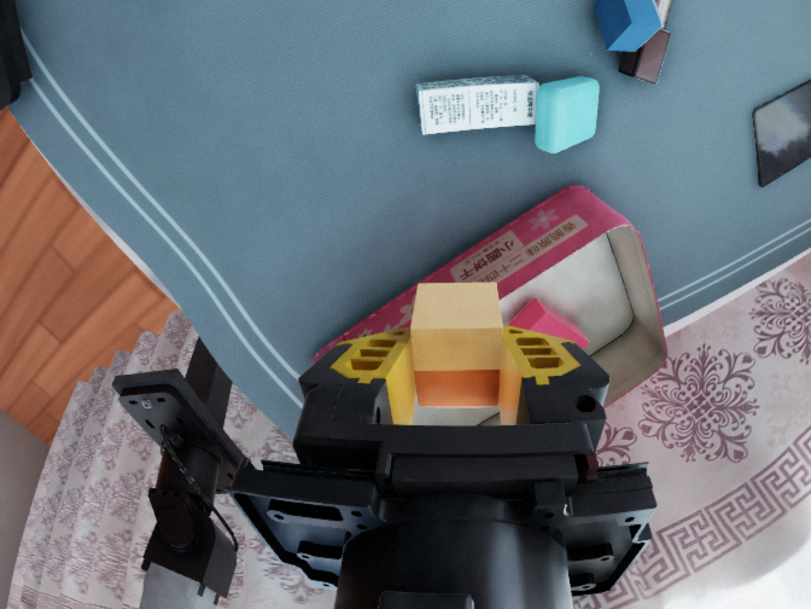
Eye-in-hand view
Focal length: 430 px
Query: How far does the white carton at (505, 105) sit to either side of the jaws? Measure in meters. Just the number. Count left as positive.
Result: -0.025
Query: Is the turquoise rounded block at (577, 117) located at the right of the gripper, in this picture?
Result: Yes
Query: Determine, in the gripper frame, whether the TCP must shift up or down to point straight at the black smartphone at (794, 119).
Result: up
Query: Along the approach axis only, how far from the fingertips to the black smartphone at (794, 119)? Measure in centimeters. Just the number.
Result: 16.6
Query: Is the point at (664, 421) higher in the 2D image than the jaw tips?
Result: No
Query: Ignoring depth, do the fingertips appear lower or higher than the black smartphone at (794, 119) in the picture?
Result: Lower
